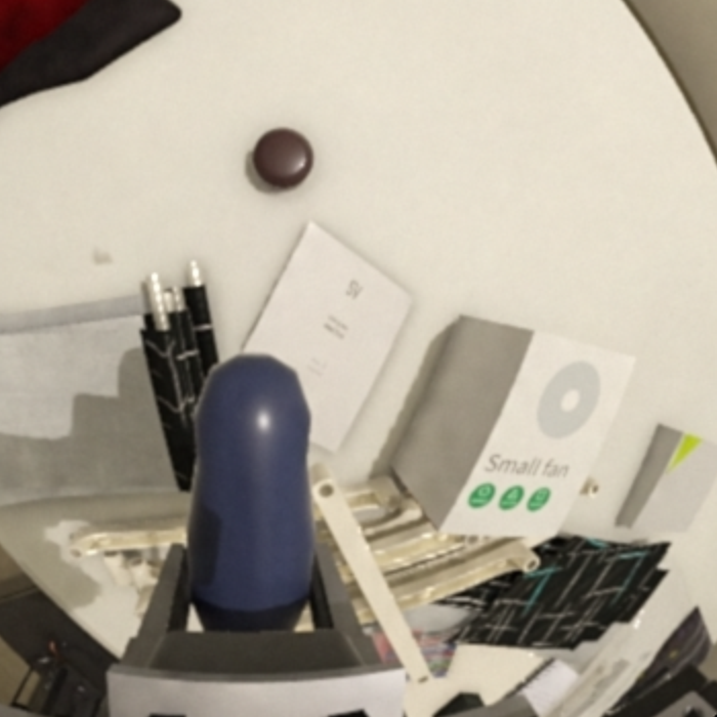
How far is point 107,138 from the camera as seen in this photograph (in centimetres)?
27.5

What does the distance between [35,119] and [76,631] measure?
1025 millimetres

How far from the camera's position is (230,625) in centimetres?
10.5

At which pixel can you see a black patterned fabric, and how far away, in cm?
(545, 603), 43.1 cm

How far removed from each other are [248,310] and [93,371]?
123mm

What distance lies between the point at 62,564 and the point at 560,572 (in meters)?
0.472

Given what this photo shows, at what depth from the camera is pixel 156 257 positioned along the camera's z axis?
0.304 meters

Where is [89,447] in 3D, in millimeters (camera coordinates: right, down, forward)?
(-193, 77, 300)

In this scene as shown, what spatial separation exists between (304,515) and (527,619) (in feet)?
1.492

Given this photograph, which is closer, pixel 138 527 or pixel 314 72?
pixel 314 72

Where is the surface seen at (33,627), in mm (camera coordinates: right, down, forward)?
(-650, 677, 753)

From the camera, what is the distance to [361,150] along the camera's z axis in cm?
32.5

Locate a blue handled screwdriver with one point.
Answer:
(255, 427)

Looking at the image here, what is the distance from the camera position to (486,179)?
355mm

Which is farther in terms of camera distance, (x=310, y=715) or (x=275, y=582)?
(x=275, y=582)

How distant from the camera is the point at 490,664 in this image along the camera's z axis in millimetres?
480

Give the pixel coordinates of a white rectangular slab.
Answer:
[347, 343]

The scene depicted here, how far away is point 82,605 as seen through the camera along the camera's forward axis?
35.0 cm

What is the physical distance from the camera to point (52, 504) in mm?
323

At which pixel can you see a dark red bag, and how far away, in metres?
(58, 11), 0.222 metres

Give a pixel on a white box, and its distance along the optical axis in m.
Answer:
[521, 429], 0.280 m

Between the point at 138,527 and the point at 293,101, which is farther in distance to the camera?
the point at 138,527
